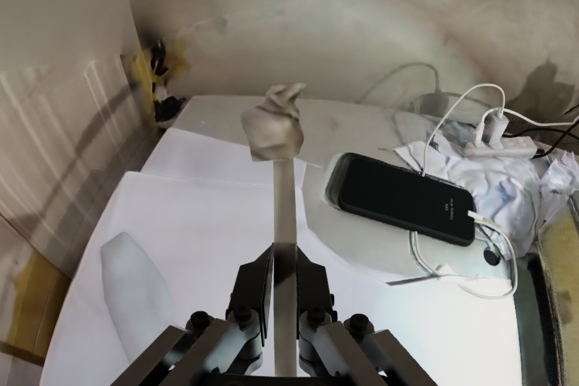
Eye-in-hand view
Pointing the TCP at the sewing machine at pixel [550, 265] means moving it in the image down.
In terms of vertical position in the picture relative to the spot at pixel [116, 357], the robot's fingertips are further up.
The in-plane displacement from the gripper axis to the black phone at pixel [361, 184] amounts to 8 cm to the right and 2 cm down.
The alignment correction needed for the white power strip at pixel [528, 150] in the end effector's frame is 36 cm to the right and 3 cm up.
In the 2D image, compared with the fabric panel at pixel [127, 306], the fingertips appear higher.
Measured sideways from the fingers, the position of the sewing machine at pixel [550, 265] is 29 cm to the right.
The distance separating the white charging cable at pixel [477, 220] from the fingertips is 25 cm.
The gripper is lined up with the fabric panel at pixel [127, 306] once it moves 15 cm to the left and 9 cm down.
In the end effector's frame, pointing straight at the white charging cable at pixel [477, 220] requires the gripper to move down.
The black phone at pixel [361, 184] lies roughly 19 cm from the fingertips.
